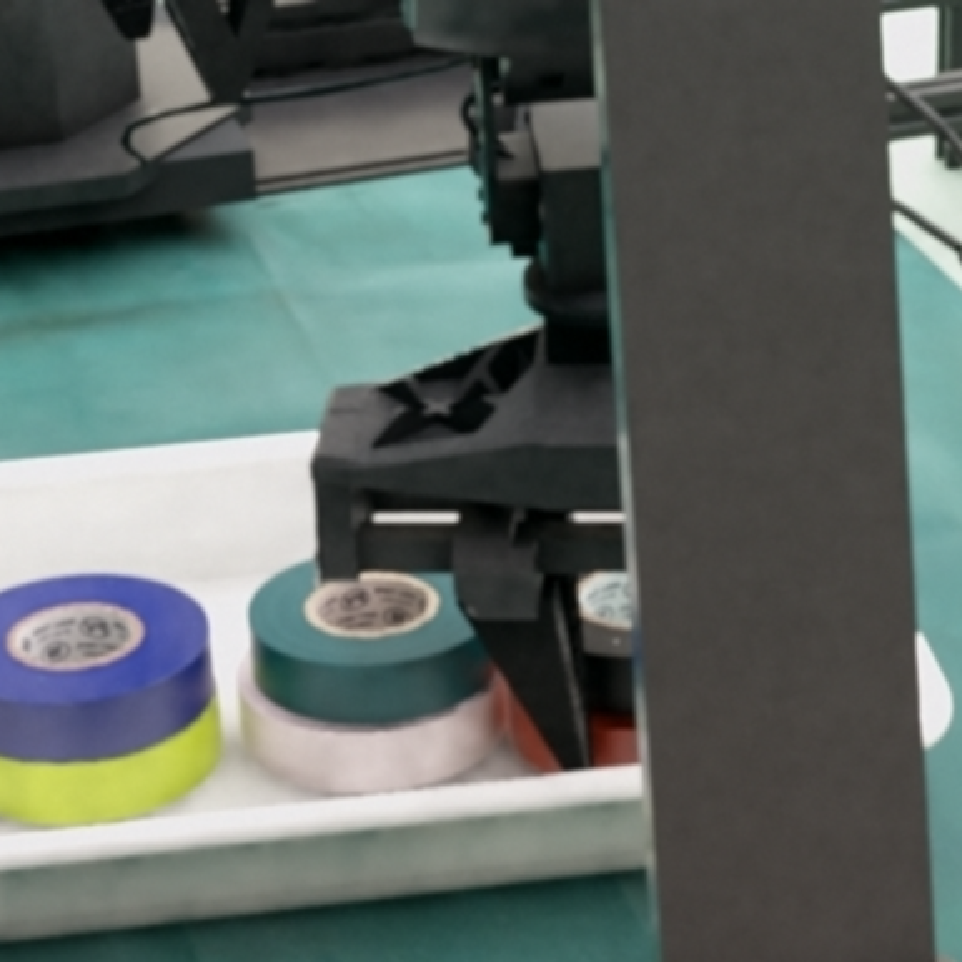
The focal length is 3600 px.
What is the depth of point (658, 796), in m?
0.518
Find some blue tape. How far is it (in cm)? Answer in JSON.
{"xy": [143, 691], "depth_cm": 96.8}
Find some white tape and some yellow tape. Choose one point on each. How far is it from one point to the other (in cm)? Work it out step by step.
White tape: pixel (408, 753), depth ≈ 98.6 cm
Yellow tape: pixel (90, 794), depth ≈ 97.5 cm
Offset in the image plane ≈ 8.6 cm
Depth offset = 98.6 − 97.5 = 1.1 cm
Total distance = √(offset in the image plane² + depth offset²) = √(8.6² + 1.1²) = 8.7 cm
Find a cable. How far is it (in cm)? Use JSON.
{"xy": [951, 240], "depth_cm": 131.0}
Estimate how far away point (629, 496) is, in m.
0.516
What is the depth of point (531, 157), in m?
0.897
